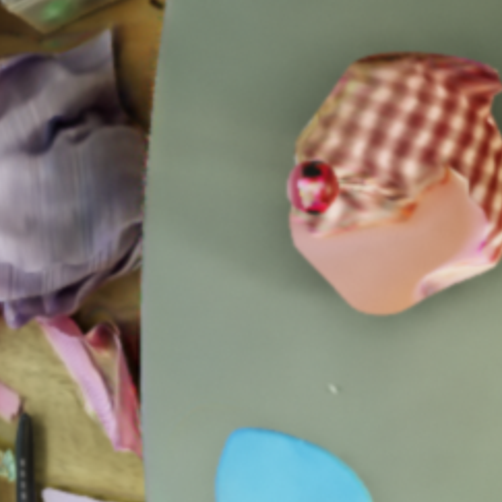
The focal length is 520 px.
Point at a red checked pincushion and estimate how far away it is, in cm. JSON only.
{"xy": [420, 176], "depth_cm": 10.6}
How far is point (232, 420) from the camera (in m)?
0.14
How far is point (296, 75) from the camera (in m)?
0.14
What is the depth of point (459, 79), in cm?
11.5
